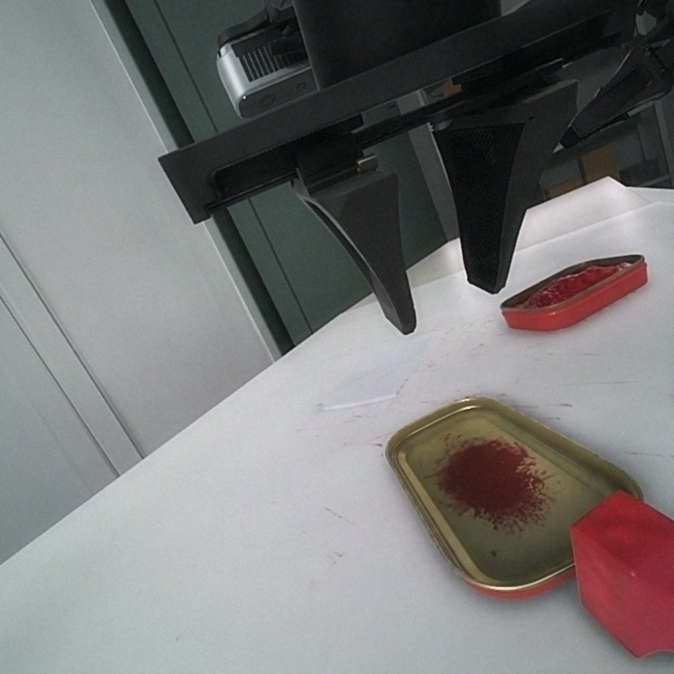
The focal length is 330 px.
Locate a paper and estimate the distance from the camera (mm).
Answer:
(397, 362), 412 mm

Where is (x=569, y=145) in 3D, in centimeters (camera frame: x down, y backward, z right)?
(-27.5, -47.6, 33.3)

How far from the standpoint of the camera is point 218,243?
47.57 inches

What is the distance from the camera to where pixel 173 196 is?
1.11m

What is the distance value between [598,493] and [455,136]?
16.4 cm

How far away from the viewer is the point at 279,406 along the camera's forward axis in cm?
45.1

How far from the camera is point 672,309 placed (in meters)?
0.26

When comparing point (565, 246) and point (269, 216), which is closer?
point (565, 246)

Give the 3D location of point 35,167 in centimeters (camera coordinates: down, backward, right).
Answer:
(-42.8, -83.6, -76.1)

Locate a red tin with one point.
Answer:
[538, 304]

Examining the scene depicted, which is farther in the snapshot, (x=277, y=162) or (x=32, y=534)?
(x=32, y=534)

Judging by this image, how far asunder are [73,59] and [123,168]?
12.70 inches

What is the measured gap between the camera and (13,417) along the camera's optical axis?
0.71 m

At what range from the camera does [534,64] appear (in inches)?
4.34

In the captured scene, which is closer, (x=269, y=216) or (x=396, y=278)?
(x=396, y=278)

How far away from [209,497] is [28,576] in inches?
7.34

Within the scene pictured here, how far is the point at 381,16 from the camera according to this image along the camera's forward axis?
80 millimetres

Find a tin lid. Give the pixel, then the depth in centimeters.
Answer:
(493, 473), 18.2 centimeters

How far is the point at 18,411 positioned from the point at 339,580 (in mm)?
887

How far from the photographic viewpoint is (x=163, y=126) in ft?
3.74
